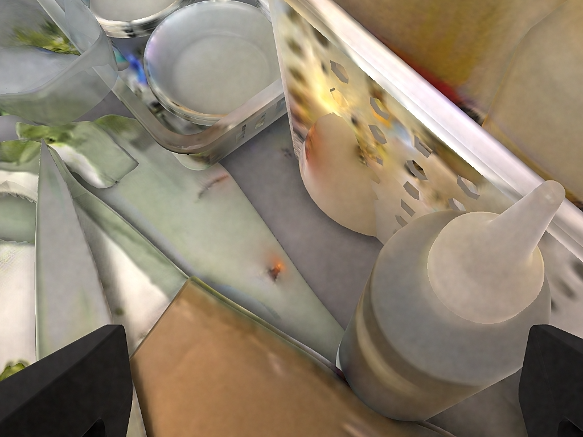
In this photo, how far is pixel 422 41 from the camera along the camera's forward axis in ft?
0.61

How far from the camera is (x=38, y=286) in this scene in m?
0.27

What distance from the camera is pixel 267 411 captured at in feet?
0.86

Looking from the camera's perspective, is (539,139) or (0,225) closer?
(539,139)

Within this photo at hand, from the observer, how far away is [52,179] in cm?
28.8

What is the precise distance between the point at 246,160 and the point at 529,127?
17.5 cm

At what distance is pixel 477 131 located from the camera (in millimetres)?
173

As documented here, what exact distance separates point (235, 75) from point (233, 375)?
0.517 ft

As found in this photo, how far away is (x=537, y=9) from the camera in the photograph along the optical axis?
0.554ft

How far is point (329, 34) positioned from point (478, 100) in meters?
0.05

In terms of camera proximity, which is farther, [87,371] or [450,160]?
[450,160]

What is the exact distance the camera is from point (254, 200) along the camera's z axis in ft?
1.06

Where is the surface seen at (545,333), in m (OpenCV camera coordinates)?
(0.036, 0.016, 0.093)

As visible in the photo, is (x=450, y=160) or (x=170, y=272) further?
(x=170, y=272)

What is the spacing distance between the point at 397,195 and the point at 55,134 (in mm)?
177

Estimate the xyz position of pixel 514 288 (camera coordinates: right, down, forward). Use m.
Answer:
(0.053, 0.016, 0.153)

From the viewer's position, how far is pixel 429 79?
0.20 meters
